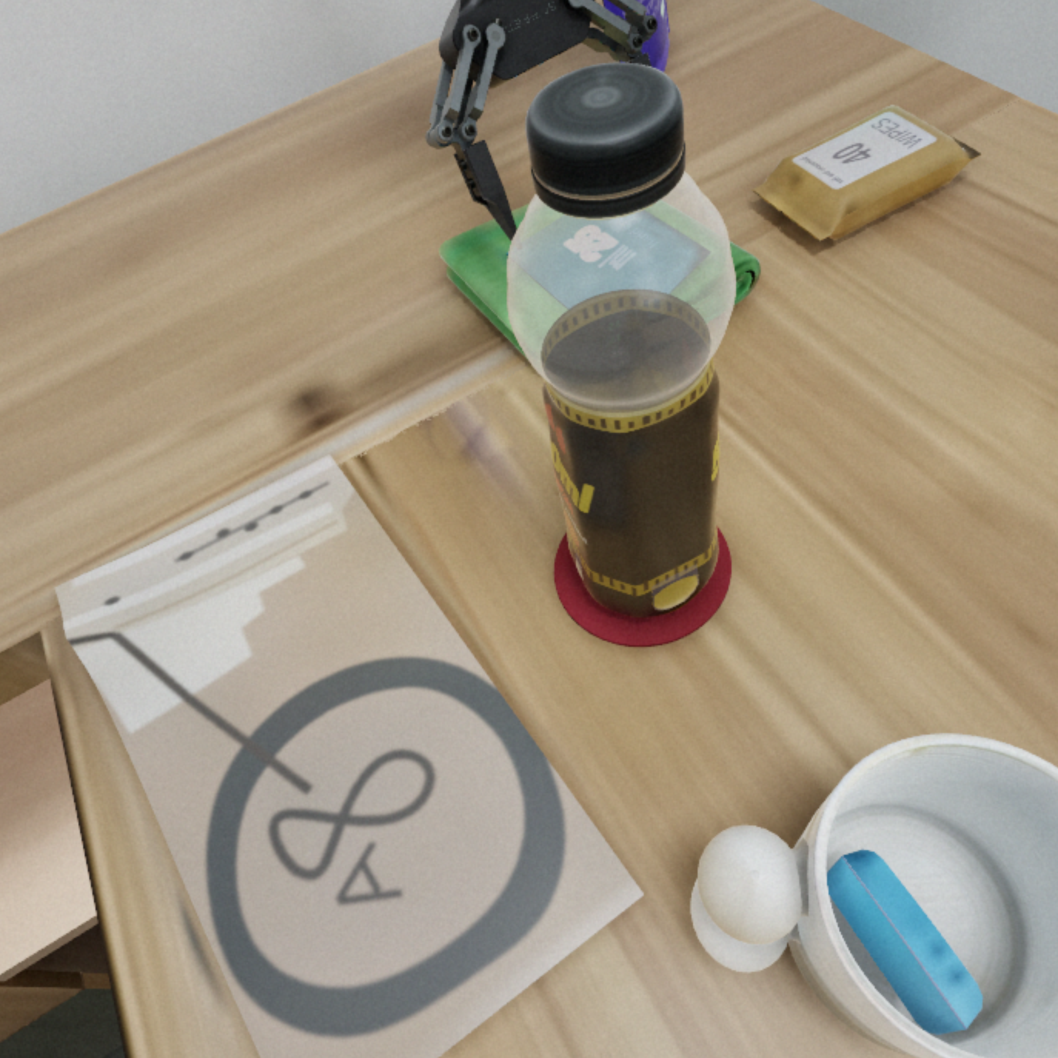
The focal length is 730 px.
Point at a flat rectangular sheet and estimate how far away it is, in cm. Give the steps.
Position in the image: (302, 718)
Opposite edges: (180, 874), (514, 713)
Size in the image = √((514 − 180)² + (874 − 713)²) = 371 px
Physical size ≈ 16.7 cm
Depth = focal length × physical size / size in the image = 730 × 16.7 / 371 = 32.9 cm
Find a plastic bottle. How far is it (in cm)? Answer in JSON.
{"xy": [573, 277], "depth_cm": 20.0}
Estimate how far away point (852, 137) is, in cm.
49.2
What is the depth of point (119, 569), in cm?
42.6
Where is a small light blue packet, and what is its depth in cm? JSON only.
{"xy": [875, 897], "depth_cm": 21.2}
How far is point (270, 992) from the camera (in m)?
0.300
